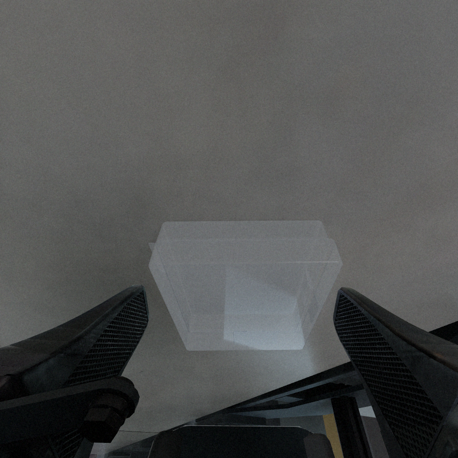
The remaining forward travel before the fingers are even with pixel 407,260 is 3.8 cm.
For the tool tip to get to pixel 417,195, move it 8.9 cm right, 5.2 cm up and 1.7 cm forward.
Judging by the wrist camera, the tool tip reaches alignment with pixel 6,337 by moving down.
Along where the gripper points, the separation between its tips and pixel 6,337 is 8.2 cm.
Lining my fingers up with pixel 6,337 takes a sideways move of 23.5 cm left.
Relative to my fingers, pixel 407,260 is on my right.
